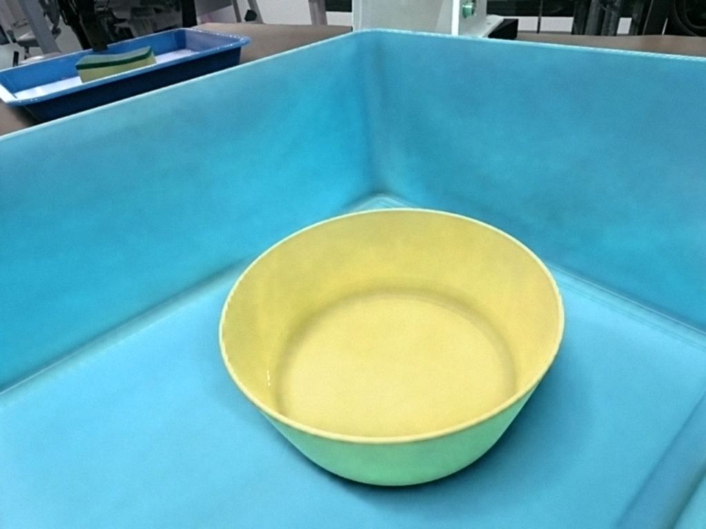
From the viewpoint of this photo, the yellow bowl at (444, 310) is 20 cm away.
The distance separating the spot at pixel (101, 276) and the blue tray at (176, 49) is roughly 75 cm.
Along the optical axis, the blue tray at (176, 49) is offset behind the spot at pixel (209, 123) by 60 cm.
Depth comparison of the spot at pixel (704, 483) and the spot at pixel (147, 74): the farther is the spot at pixel (147, 74).
